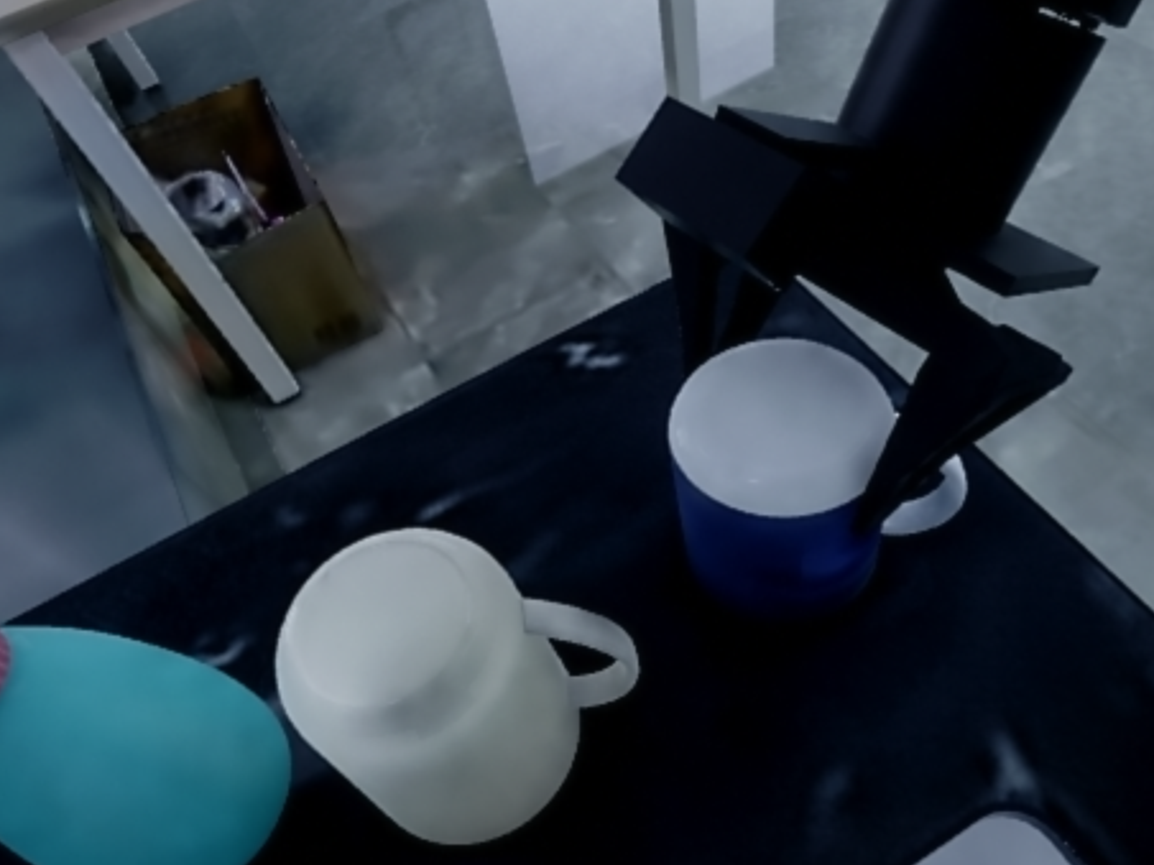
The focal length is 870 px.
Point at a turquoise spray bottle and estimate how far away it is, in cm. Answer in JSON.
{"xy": [105, 715], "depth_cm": 25.9}
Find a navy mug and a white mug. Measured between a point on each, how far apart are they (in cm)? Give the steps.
Navy mug: pixel (785, 514), depth ≈ 27.7 cm
White mug: pixel (384, 631), depth ≈ 26.6 cm
Gap in the image plane ≈ 12.9 cm
Depth gap = 27.7 − 26.6 = 1.1 cm
Distance = √(gap in the image plane² + depth gap²) = √(12.9² + 1.1²) = 12.9 cm
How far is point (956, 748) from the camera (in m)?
0.314
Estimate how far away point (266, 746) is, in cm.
32.2
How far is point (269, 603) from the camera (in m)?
0.391
